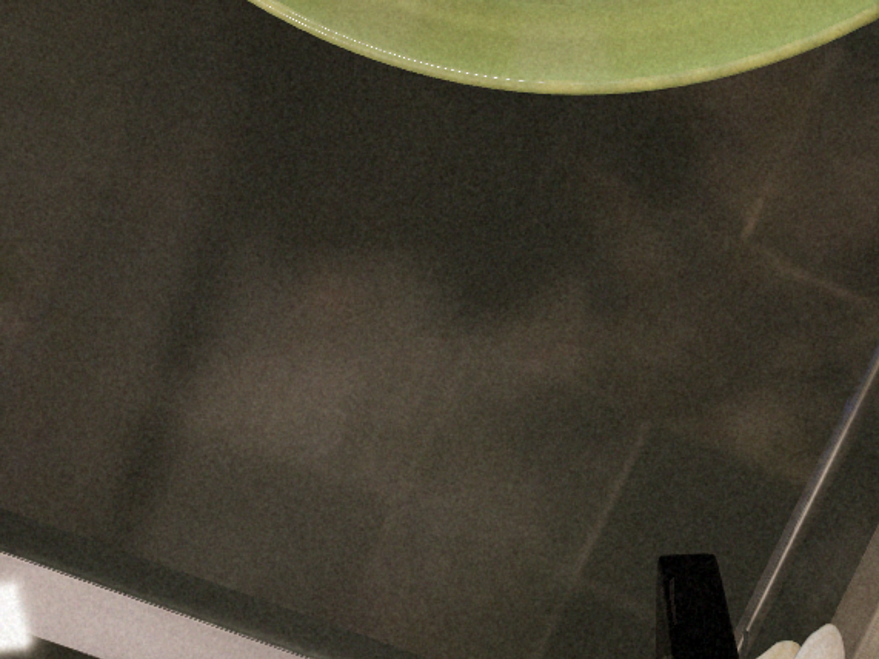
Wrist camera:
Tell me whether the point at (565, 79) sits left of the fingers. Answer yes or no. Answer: yes
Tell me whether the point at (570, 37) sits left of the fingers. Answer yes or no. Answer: yes
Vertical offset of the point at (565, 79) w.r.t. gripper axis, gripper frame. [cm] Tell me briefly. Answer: Estimate: 6.9 centimeters up.
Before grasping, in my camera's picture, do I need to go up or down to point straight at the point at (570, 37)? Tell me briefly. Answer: Looks like up.
